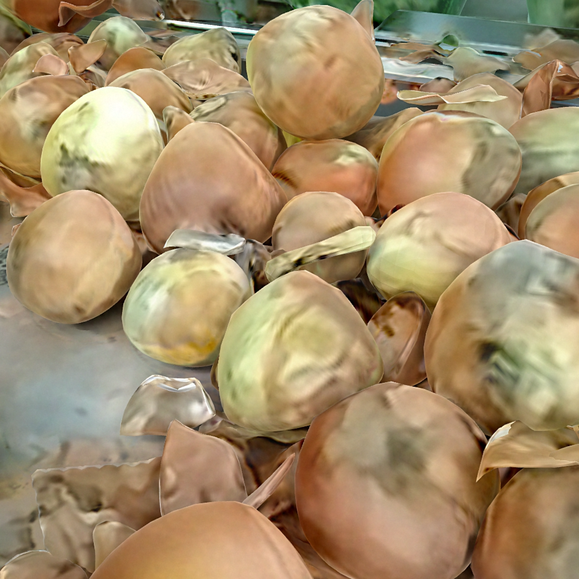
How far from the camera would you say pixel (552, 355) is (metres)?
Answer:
0.265 m
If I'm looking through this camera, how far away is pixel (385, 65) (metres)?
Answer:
0.590 m
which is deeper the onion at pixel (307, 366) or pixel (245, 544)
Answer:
The onion at pixel (307, 366)
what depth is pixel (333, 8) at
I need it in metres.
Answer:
0.450 m
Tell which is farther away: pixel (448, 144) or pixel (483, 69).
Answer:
Pixel (483, 69)
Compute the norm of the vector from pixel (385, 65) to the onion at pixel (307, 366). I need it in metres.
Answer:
0.385 m
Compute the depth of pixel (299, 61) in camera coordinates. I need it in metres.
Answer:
0.426 m
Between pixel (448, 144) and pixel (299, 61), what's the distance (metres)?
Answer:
0.112 m
